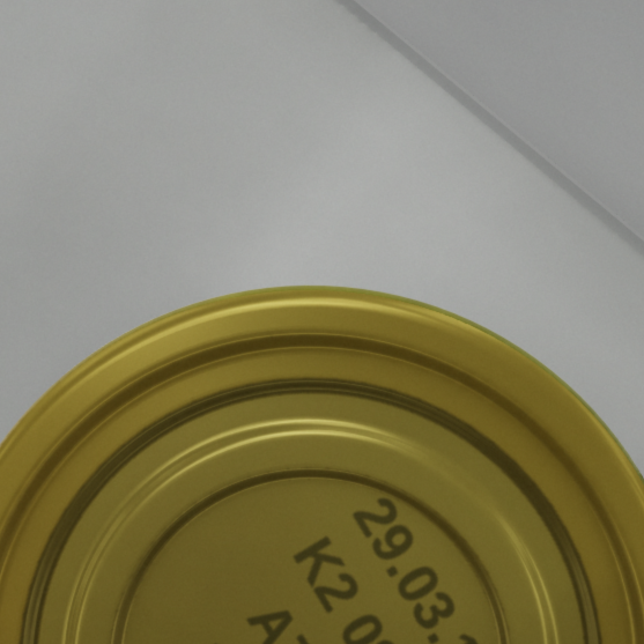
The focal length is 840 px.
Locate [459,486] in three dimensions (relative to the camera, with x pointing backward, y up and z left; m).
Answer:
(-0.079, -0.016, -0.013)

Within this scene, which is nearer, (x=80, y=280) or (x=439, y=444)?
(x=439, y=444)

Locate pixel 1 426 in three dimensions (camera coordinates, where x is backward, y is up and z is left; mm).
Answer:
(-194, -24, 73)

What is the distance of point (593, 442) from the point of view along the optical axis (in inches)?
3.03

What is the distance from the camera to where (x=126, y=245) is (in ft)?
0.66

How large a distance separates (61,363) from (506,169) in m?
0.11

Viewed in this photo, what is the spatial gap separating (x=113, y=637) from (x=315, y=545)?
0.02 m

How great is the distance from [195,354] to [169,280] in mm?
122

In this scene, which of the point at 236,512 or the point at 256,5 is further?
the point at 256,5

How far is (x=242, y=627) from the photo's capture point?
80mm

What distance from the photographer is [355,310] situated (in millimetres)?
78

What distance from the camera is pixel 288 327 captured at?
0.08m

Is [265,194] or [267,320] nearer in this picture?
[267,320]

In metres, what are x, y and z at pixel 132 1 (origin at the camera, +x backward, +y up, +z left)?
(-0.214, 0.080, 0.047)

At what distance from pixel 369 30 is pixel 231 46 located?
34mm

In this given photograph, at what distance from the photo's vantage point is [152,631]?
0.08m

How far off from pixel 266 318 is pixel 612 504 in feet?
0.12

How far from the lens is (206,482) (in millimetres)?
80

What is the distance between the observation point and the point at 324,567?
8.0 cm

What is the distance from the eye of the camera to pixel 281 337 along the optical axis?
0.08 metres

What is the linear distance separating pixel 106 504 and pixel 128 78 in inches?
6.00
